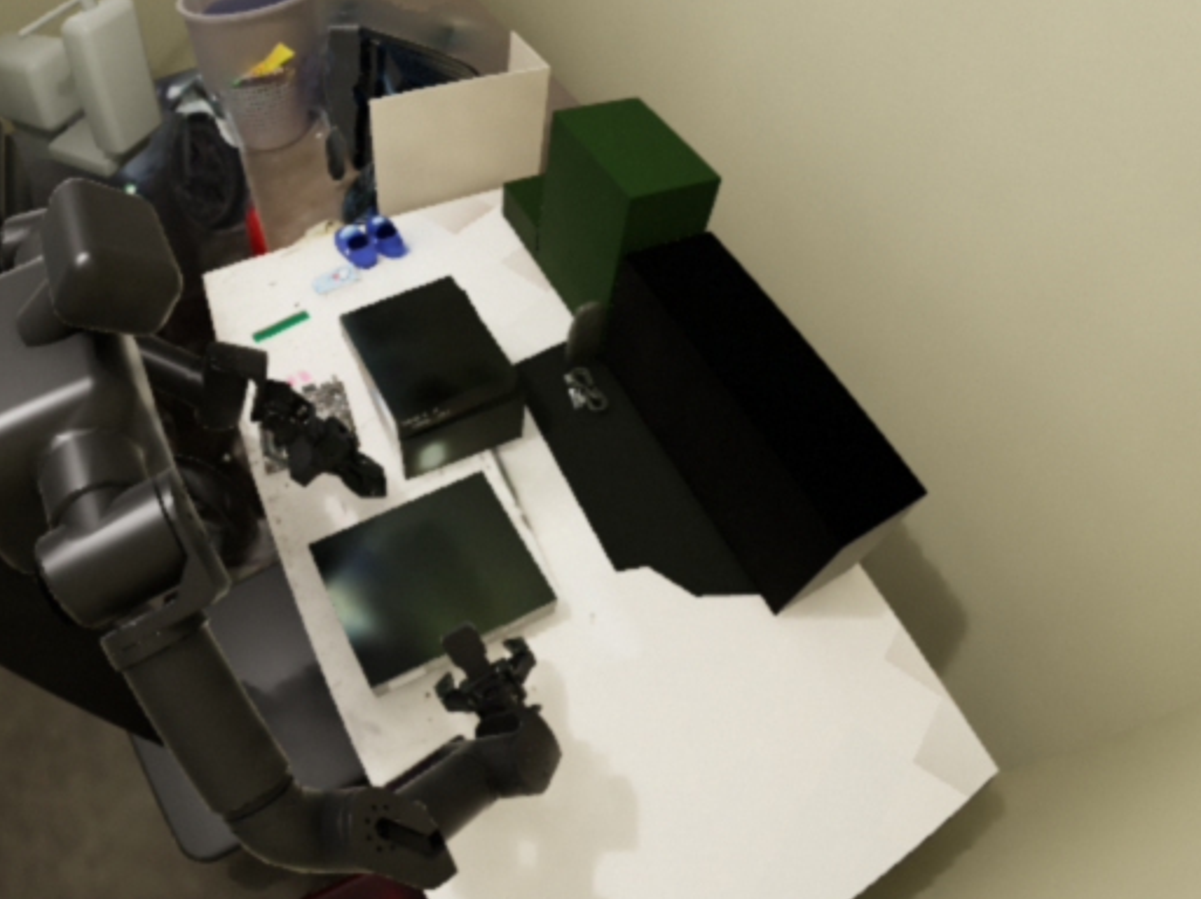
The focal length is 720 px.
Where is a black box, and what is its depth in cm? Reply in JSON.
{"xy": [797, 485], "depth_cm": 104.3}
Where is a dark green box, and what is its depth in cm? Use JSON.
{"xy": [635, 202], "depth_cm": 119.8}
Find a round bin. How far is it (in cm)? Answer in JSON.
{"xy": [237, 71], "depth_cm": 167.8}
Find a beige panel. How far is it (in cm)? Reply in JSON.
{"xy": [441, 132], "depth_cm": 159.9}
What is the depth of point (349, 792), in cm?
52.0
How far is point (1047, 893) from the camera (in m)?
0.904
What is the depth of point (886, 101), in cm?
146.8
